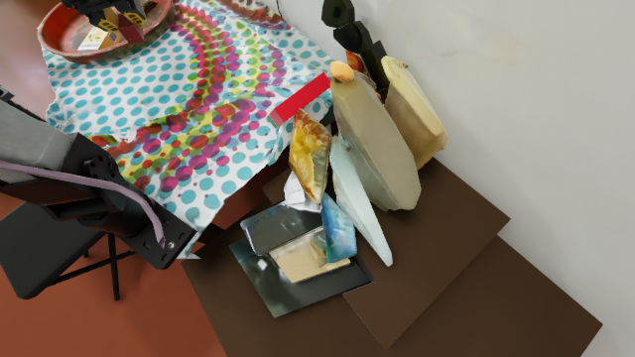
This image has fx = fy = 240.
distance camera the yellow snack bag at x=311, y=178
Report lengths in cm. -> approximately 36.1 cm
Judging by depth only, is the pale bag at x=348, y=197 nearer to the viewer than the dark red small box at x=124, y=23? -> yes
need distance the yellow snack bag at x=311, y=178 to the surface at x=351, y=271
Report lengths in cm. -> approximately 18.1 cm
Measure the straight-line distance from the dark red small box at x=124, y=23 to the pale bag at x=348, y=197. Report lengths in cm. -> approximately 51.7 cm
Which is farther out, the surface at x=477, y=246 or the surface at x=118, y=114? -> the surface at x=118, y=114
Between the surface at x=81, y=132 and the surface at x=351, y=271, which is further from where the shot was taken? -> the surface at x=81, y=132
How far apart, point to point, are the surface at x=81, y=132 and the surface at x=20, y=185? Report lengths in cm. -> approximately 32.5 cm
